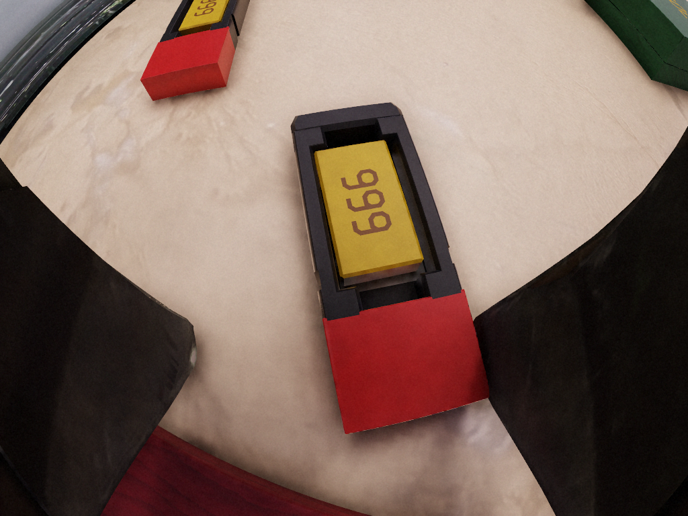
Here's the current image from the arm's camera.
Can you tell how far the gold bar at (369, 189) is from the camera? Use millimetres. Just the number.
=> 94
Estimate the true distance between the rectangular container at (170, 68) and the gold bar at (369, 189). Use millimetres. Just the number.
=> 100
How far back from the lens is the rectangular container at (170, 68)? Use millimetres. Just the number.
=> 115
The spot at pixel (213, 178) is how far from the spot at pixel (70, 125)? Use millimetres. Just the number.
=> 102
Give me the depth of the spot at pixel (70, 125). Use millimetres. Just the number.
=> 128
Next, the distance between the spot at pixel (72, 178) and the spot at pixel (86, 412). Use millimetres. Just the number.
=> 122
Work out how far the spot at pixel (41, 366) is from the spot at pixel (170, 198). Use millimetres. Just the number.
=> 87
